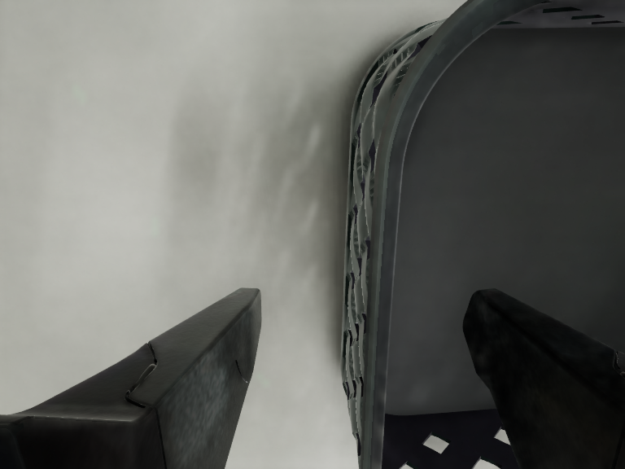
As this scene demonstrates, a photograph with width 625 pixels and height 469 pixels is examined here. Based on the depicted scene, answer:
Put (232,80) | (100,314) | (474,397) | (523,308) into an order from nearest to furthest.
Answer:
(523,308)
(232,80)
(100,314)
(474,397)

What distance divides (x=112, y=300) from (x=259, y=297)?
57 millimetres

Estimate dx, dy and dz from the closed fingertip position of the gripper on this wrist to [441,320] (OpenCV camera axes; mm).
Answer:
(29, 8, 38)

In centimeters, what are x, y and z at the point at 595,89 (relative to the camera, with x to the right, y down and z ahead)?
(7.5, -3.8, 12.4)

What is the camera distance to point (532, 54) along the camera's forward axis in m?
0.119

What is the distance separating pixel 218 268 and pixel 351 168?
4.8cm

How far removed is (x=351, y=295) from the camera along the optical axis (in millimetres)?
126

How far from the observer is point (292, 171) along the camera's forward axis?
0.128m

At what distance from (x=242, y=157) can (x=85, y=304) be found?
64mm

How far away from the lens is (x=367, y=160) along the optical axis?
0.098 meters

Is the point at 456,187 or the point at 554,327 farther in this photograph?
the point at 456,187

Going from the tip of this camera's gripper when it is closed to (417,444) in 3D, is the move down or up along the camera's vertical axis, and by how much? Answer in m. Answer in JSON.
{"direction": "down", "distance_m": 0.049}

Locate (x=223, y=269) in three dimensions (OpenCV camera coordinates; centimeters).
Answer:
(-2.6, 1.0, 13.7)

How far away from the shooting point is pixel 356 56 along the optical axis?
0.118 metres

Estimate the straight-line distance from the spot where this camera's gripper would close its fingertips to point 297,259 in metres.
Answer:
0.036

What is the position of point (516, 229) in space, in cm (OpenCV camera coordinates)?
(6.0, -0.2, 13.8)

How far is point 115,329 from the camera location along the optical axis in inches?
5.53

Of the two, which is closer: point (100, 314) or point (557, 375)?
point (557, 375)

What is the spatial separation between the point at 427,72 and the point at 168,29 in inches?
2.93

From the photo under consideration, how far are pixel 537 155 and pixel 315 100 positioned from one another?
6.4 centimetres

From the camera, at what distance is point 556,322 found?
8.5 cm

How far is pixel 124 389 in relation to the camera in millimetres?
62

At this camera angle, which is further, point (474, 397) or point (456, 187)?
point (474, 397)

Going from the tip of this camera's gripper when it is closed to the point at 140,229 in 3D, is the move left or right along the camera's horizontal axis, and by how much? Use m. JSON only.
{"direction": "left", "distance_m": 0.060}

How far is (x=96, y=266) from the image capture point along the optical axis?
0.433 ft

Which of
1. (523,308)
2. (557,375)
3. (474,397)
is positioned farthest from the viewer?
(474,397)

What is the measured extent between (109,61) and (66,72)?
1.1cm
